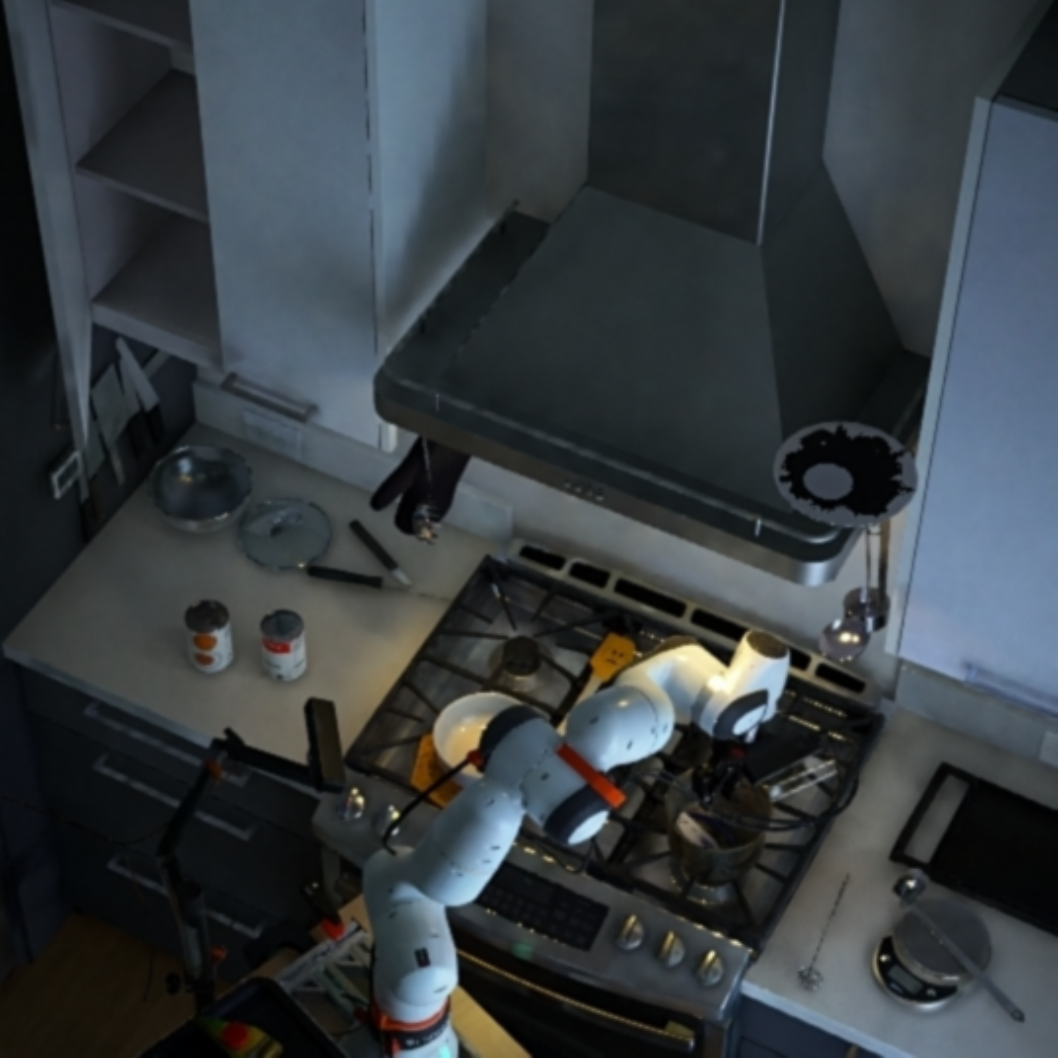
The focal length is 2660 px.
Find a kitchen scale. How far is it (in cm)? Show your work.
Position in the image: (899, 956)
Edge pixels: (882, 935), (949, 1006)
Size in the image = sqrt((949 - 882)^2 + (1006 - 935)^2) = 98 px
Real size: about 15.3 cm
Depth = focal length * real size / size in the image = 2660 * 15.3 / 98 = 415.3 cm
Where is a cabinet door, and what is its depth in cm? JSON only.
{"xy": [40, 79], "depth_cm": 398.1}
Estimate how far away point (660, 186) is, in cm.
380.6
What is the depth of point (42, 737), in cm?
494.3
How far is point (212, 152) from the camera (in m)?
4.099
